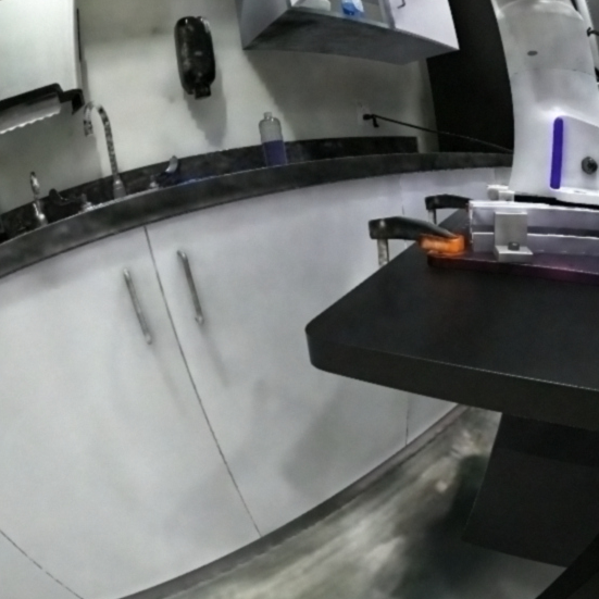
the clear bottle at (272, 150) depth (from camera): 91.6 cm
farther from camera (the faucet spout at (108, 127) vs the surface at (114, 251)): the faucet spout at (108, 127)
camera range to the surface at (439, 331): 19.5 cm
